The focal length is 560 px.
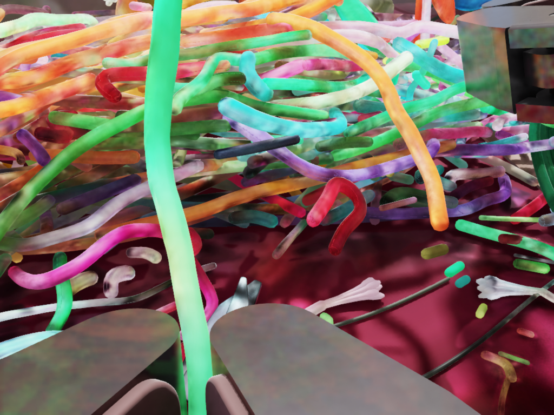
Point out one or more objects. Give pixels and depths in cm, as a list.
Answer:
- short turquoise strand [272, 125]: 20.4 cm
- stem wire [396, 303]: 25.8 cm
- orange strand [396, 105]: 23.9 cm
- long green strand [202, 353]: 11.1 cm
- short green cylinder [543, 269]: 27.5 cm

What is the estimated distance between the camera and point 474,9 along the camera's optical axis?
0.442m

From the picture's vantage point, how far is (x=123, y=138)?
0.254 m

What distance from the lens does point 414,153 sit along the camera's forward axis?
0.765 feet

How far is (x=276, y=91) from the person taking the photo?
0.298 metres

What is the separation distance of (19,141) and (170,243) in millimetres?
166

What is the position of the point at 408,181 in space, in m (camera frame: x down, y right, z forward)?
(-0.015, 0.076, 0.326)

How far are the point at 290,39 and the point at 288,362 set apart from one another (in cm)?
20.0

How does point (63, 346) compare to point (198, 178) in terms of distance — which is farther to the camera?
point (198, 178)

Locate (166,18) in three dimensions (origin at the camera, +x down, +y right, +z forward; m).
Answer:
(-0.043, -0.025, 0.128)

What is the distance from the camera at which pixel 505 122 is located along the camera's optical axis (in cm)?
34.0

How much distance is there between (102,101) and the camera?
10.28 inches

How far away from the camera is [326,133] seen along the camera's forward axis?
23.4 cm

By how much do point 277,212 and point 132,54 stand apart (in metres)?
0.139

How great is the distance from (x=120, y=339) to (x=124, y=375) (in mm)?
12

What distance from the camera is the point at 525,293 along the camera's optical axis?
0.864 ft

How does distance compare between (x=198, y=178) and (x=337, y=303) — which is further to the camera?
(x=198, y=178)

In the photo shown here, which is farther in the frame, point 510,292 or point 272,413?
point 510,292
